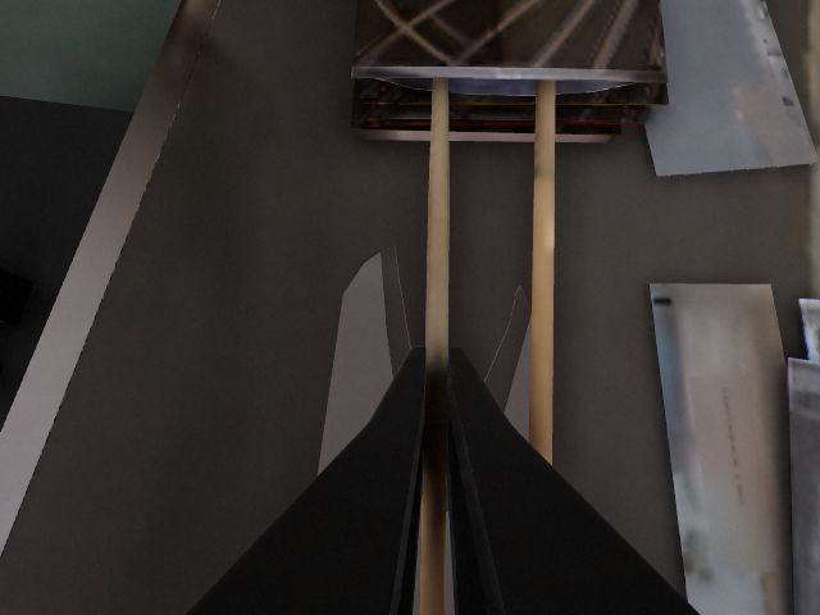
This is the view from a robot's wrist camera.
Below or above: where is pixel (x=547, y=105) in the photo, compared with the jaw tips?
Above
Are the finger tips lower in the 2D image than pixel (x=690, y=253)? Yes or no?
Yes
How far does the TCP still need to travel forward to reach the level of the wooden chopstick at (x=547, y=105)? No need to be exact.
Approx. 2 inches
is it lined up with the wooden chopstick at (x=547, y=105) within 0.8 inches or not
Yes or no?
No
